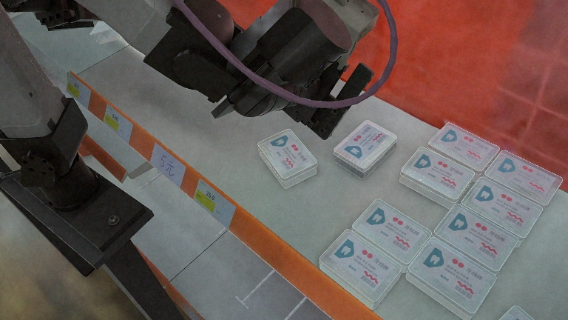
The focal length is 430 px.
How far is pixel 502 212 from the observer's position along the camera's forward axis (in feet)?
1.710

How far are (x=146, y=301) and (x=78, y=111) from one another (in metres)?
0.442

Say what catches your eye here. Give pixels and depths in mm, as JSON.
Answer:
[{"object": "clear box", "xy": [493, 248], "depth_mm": 492}]

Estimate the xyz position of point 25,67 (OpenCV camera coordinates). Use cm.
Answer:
(-25.8, -9.3, 43.0)

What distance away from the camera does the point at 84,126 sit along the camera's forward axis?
530 mm

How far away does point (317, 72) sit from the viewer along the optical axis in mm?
391

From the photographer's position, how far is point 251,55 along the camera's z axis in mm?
382

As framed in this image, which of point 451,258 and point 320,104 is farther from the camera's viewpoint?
point 451,258

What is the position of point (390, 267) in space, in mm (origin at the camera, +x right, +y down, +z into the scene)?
(120, 122, 487)

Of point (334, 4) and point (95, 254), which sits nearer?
point (334, 4)

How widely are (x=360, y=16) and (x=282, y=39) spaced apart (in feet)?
0.383

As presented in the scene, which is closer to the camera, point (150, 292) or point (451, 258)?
point (451, 258)

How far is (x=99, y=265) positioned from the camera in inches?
21.13

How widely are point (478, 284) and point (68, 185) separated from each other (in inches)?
19.70

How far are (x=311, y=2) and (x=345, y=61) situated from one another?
10.8 cm

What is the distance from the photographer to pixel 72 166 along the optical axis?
54.0 centimetres

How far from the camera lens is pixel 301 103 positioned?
1.218 feet

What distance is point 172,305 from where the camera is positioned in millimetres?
898
